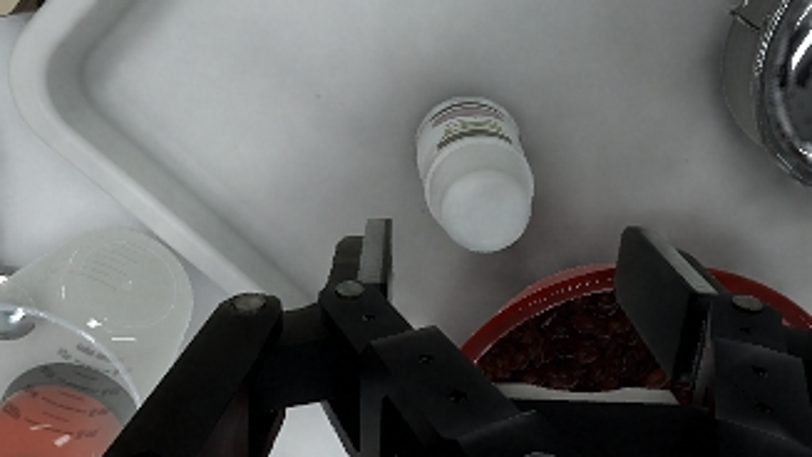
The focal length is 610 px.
Q1. Width of the small white container at column 473, row 197 greater than 4 inches? Return a boolean.
A1. false

Q2. Measure how far the clear measuring cup at column 78, row 326 and the small white container at column 473, row 197 are from each other.
A2. 5 inches

Q3. In this picture, how far from the camera is the clear measuring cup at column 78, row 326?
A3. 8 inches

